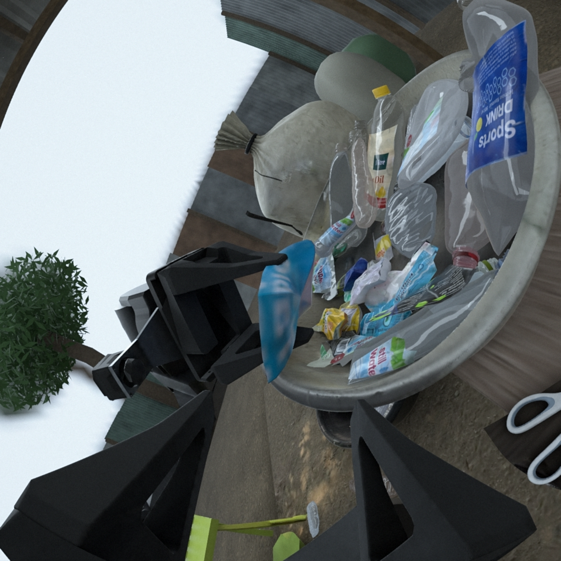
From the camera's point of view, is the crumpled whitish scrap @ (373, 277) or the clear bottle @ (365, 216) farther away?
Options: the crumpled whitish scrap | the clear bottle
the clear bottle
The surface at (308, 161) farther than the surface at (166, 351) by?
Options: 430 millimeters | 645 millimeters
430 millimeters
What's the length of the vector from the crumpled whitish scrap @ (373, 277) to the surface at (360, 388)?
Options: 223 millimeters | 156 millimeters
223 millimeters
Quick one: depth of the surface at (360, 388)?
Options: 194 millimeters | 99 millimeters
194 millimeters
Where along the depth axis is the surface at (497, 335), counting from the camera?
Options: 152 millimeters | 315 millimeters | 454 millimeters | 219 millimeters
219 millimeters
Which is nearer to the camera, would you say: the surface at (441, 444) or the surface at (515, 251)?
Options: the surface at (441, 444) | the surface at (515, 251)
the surface at (515, 251)
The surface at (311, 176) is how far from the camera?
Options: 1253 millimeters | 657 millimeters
657 millimeters
